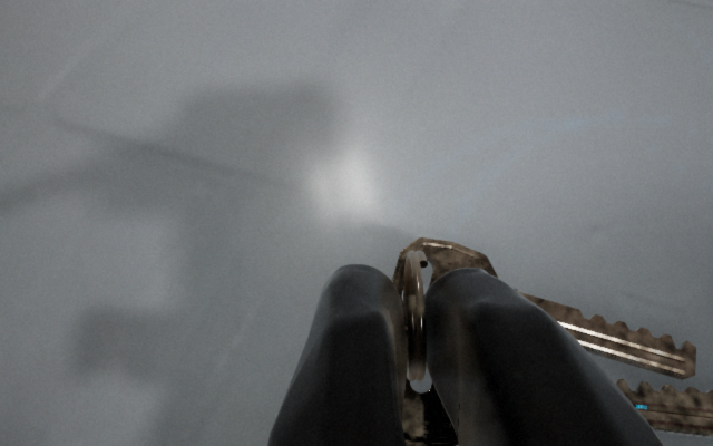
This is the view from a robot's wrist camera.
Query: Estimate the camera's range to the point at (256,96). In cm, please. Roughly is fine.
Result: 20cm
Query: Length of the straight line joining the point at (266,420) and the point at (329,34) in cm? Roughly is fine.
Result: 13cm
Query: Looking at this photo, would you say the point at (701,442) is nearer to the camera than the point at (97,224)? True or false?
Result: true
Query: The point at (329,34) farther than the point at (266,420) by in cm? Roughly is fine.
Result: 6cm
